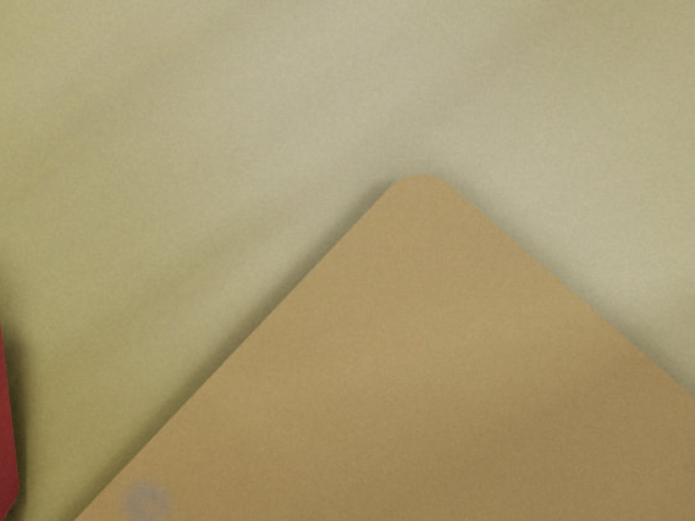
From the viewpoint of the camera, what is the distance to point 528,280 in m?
0.11

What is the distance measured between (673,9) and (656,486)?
0.152 ft

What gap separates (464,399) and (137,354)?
0.03 meters

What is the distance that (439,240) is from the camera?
110 millimetres

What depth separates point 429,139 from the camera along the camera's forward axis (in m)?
0.12

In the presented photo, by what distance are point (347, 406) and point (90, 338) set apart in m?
0.03

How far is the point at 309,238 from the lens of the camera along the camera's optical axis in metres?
0.11

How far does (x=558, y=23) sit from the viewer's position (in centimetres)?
11.7

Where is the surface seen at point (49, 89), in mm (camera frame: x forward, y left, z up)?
(118, 29, 16)

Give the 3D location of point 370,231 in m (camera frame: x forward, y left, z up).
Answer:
(0.110, -0.002, 0.003)

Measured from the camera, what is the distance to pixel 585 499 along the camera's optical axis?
10.4 centimetres

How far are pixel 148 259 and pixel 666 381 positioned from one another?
0.160 feet

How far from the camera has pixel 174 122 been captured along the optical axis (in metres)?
0.12

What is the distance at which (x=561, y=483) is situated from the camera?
0.10m

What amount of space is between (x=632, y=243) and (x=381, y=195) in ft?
0.08

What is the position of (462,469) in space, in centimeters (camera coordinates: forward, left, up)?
(10.5, -1.0, -1.8)

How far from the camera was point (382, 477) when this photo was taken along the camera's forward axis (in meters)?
0.10
